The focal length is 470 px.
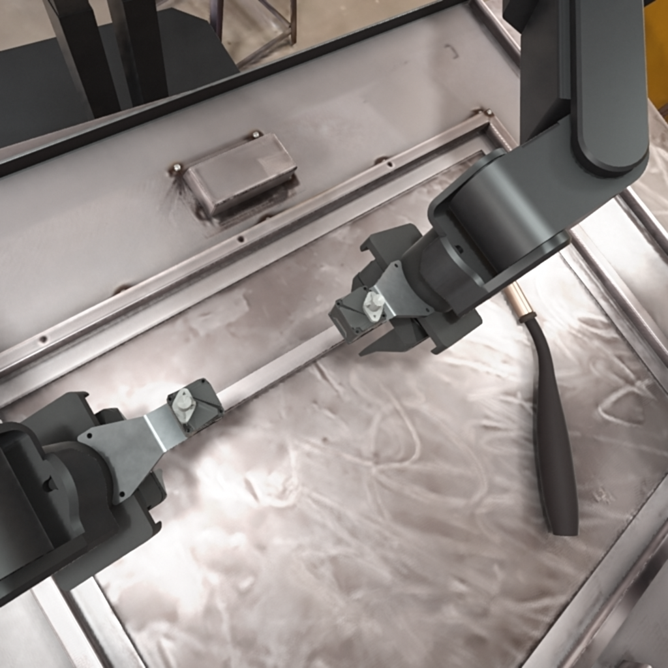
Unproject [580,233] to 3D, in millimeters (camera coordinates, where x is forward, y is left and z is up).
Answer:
(582, -304, 124)

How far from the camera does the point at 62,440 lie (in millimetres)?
286

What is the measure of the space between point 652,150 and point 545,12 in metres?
0.476

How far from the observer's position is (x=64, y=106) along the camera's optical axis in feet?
3.305

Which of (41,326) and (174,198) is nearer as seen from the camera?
(41,326)

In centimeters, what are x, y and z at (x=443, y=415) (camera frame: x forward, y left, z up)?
(49.6, -11.5, -8.6)

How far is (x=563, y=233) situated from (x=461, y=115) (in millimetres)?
390

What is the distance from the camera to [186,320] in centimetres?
46.3

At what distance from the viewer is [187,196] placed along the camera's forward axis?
0.494m

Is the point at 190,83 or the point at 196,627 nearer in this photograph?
the point at 196,627

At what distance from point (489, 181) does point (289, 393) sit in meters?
0.273

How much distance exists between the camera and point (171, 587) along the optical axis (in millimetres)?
400

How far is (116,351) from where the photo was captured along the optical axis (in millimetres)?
441

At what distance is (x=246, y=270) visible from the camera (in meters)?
0.486

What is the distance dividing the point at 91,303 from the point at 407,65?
48.5 cm

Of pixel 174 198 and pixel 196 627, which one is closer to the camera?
pixel 196 627

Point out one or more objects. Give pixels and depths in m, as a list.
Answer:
- long silver metal strip (250, 381): 0.440 m
- stool (292, 10): 1.373 m
- black welding torch (556, 468): 0.475 m

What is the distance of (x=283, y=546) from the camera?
16.83 inches
